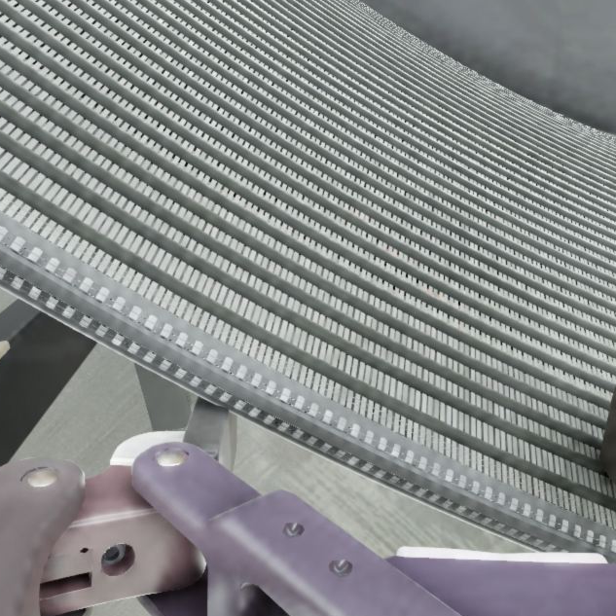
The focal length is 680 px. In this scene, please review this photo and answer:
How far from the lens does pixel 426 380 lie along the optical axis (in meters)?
0.155

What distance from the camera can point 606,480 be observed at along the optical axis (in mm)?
159

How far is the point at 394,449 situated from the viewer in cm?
13.8

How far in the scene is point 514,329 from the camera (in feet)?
0.599

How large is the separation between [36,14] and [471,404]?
0.133 metres

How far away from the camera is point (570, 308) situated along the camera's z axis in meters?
0.201

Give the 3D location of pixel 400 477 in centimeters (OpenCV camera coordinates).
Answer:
(1.9, 3.4, 13.8)

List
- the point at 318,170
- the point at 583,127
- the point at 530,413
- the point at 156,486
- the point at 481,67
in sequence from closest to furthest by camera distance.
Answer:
1. the point at 156,486
2. the point at 530,413
3. the point at 318,170
4. the point at 583,127
5. the point at 481,67

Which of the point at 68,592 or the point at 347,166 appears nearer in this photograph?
the point at 68,592

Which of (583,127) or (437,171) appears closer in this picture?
(437,171)

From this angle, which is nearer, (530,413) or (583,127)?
(530,413)

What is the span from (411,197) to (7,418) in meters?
0.460

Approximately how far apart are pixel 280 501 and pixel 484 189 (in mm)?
160

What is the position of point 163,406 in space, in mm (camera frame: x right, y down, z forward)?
(-230, 157, 1098)

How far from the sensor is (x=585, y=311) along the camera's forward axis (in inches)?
7.96

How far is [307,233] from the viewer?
0.165 m

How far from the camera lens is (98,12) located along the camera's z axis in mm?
170

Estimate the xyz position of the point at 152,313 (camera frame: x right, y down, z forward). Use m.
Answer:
(-0.028, 0.001, 0.125)

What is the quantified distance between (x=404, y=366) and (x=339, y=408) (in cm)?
2.5

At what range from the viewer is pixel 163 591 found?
11.2 centimetres

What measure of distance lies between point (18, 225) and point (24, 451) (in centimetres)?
120.2

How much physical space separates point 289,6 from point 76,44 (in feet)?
0.357

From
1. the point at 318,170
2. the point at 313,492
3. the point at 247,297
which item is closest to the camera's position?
the point at 247,297
